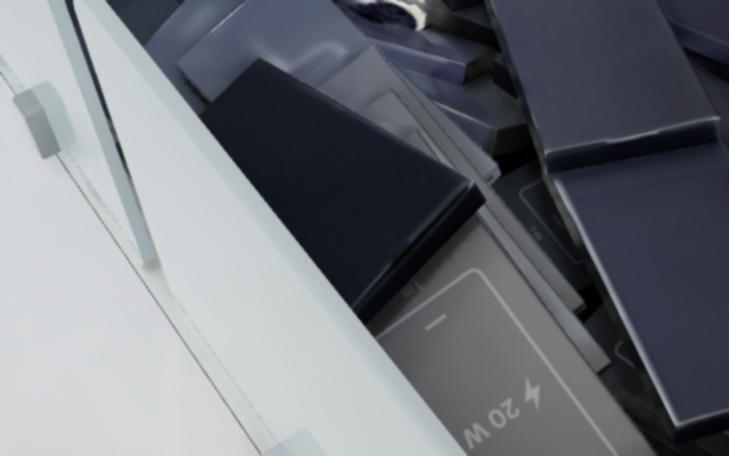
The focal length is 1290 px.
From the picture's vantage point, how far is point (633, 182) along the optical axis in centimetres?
67.4

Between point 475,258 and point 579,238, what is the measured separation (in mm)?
63

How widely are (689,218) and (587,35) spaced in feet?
0.481

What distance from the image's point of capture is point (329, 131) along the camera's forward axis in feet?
2.199

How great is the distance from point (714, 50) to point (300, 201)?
28.7cm

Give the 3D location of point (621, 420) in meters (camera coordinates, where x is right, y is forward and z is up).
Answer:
(0.119, 0.598, -0.089)

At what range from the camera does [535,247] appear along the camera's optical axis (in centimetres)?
67.8

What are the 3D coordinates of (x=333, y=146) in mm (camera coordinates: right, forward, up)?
(-16, 662, 42)

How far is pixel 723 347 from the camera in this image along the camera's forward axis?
1.942ft

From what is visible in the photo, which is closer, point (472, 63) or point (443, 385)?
point (443, 385)

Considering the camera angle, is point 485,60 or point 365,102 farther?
point 485,60

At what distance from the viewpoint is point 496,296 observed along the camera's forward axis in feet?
2.041

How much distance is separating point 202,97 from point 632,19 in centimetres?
26.1

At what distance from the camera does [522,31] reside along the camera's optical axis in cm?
75.9

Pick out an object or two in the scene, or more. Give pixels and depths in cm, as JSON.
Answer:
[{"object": "flat dark box", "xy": [632, 59], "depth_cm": 72.3}]

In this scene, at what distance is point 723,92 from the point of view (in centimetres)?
75.4

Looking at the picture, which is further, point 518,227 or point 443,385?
point 518,227

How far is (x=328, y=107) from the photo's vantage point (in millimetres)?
682
